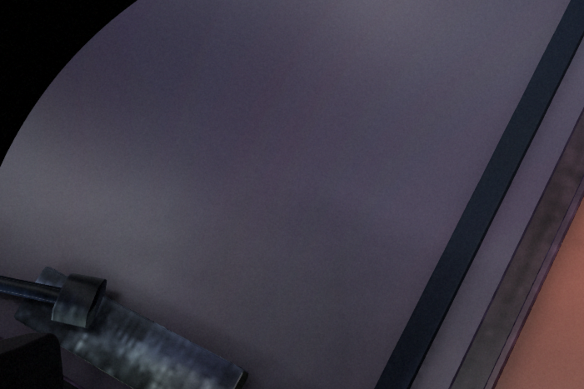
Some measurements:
How far does the hand have to reach forward to get level with the point at <28, 224>, in cm? A rough figure will do. Number only.
4
Before grasping, in my camera's picture, do I need to go up or down to point straight at the point at <28, 224>?
up
From the wrist camera view, is the point at <28, 224> on the gripper's left side? (yes/no)
yes
